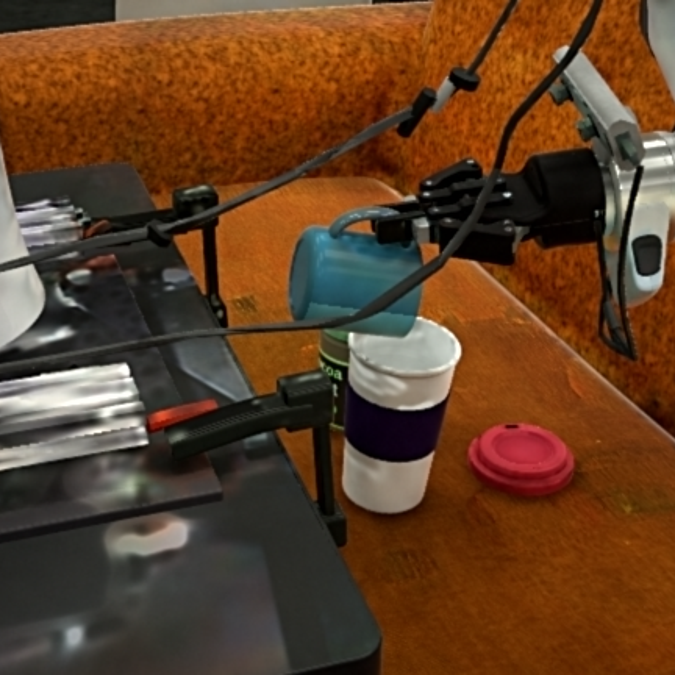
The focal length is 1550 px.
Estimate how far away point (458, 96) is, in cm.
186.3
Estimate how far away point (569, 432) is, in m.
1.456
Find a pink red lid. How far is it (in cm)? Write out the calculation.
Location: (514, 447)
Edge pixels: (467, 459), (573, 459)
Span in pixels = 573 - 467 = 106 px
True span ≈ 9.5 cm
Distance = focal length * true span / span in pixels = 1550 * 9.5 / 106 = 138.9 cm
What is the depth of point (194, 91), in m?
1.826
